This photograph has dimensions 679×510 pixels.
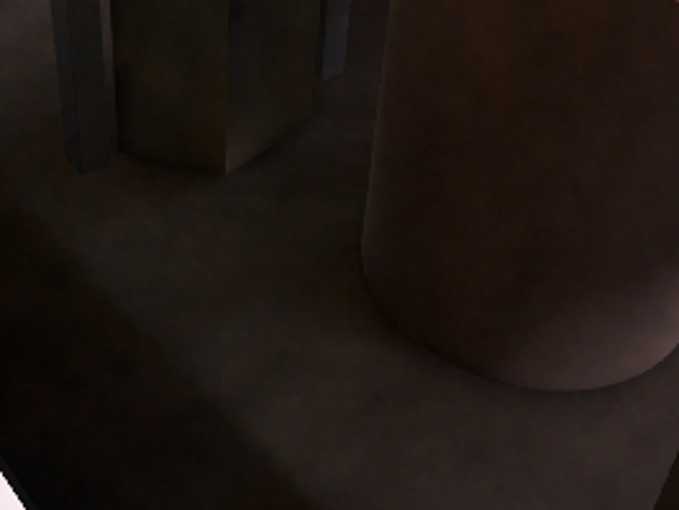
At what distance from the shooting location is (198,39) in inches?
39.75

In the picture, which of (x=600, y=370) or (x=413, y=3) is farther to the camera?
(x=600, y=370)

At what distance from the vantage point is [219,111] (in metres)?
1.060

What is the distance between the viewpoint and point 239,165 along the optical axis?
3.680ft

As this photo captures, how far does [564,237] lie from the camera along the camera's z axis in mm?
834

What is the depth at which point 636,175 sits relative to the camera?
0.793 metres

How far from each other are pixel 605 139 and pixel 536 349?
0.695 ft

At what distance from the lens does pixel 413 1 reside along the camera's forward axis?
805 mm

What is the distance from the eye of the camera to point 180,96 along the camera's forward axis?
105.8 centimetres

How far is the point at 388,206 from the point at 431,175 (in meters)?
0.083

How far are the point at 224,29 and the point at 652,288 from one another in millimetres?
415

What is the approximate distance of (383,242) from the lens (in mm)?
965

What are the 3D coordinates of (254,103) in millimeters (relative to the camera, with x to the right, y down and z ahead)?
(-79, -141, 1087)

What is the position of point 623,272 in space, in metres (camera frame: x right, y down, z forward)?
(0.209, 0.013, 0.862)

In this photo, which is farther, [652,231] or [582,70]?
[652,231]

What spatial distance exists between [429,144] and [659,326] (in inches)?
9.76

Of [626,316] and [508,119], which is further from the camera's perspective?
[626,316]
